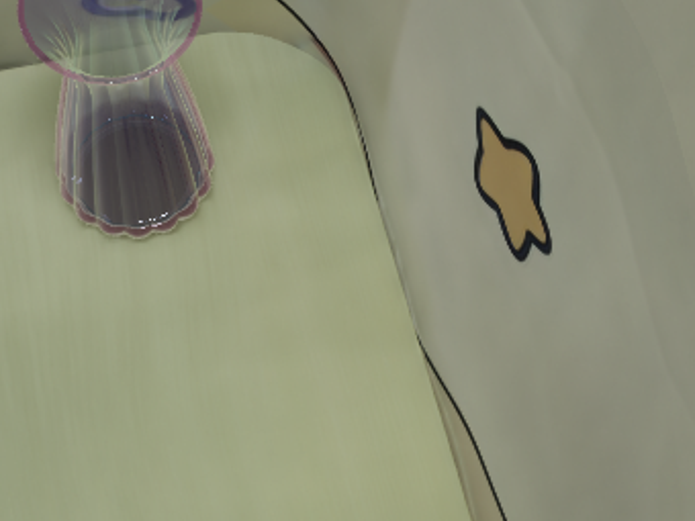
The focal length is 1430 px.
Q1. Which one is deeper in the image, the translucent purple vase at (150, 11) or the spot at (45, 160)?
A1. the spot at (45, 160)

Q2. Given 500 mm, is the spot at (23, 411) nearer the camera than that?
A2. no

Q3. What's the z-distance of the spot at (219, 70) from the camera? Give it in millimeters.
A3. about 1051 mm

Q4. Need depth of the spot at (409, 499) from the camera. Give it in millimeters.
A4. about 932 mm

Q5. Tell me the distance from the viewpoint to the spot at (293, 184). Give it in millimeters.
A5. about 1018 mm

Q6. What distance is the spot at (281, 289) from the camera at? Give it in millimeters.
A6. about 985 mm

